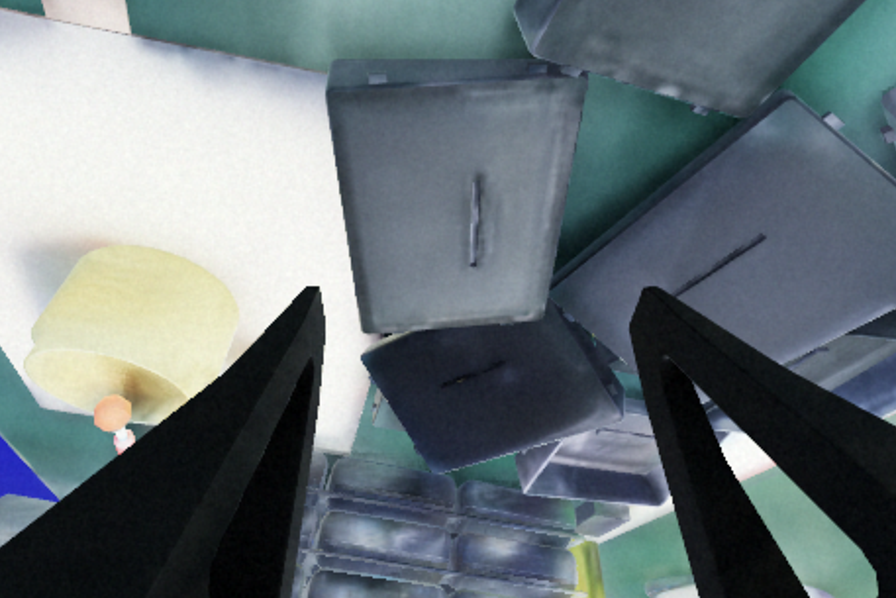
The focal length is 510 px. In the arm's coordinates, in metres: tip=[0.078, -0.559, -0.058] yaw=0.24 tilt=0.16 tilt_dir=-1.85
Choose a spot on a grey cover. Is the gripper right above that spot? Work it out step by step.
Grey cover: pixel (442, 136)
Spot straight below the gripper: (479, 230)
Gap right in the picture: about -0.011 m
Gap up in the picture: about 0.027 m
Picture right, in the arm's axes = (cos(yaw), sin(yaw)) = (cos(0.24), sin(0.24)) = (0.971, 0.238)
Picture up, in the arm's axes = (-sin(yaw), cos(yaw)) = (-0.238, 0.971)
Move = gap right * picture right + gap up * picture up = -0.011 * (0.971, 0.238) + 0.027 * (-0.238, 0.971) = (-0.017, 0.024) m
Target = tip + move = (0.078, -0.559) + (-0.017, 0.024) = (0.061, -0.535) m
Length of the move = sqrt((-0.017)^2 + 0.024^2) = 0.029 m
Lined up (within 0.02 m)? 0.029 >= 0.02, so no
